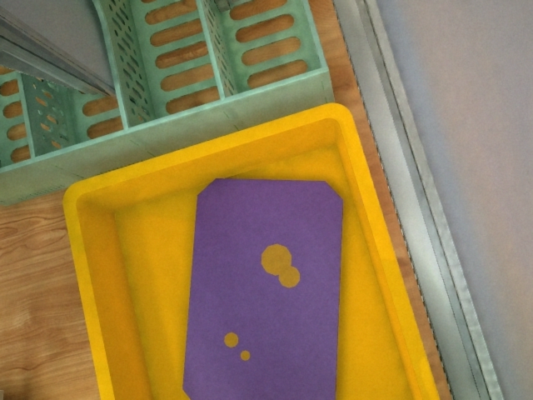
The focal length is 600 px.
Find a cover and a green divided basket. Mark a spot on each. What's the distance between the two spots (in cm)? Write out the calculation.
Cover: pixel (266, 250), depth: about 51.9 cm
Green divided basket: pixel (127, 147), depth: about 50.7 cm
Gap across the image: about 14.7 cm
Depth gap = 51.9 - 50.7 = 1.2 cm
Total distance = sqrt(gap across the image^2 + depth gap^2) = sqrt(14.7^2 + 1.2^2) = 14.7 cm
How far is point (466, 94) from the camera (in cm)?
35.6
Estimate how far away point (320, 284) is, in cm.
50.7
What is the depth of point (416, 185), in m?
0.569
